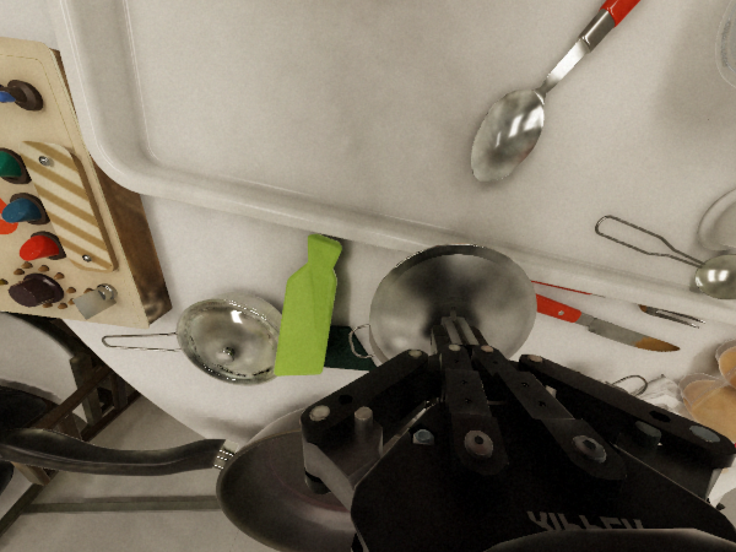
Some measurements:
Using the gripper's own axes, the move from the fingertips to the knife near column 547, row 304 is 102 mm to the right, 11 mm down and 82 mm forward.
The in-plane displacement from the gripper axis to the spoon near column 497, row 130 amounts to 33 mm to the right and 123 mm up.
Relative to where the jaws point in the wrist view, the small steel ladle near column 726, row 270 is 24 mm up.
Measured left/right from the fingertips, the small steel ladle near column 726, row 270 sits 237 mm to the right.
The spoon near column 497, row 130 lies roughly 139 mm from the fingertips.
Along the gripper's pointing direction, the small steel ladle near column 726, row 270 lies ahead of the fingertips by 76 mm.
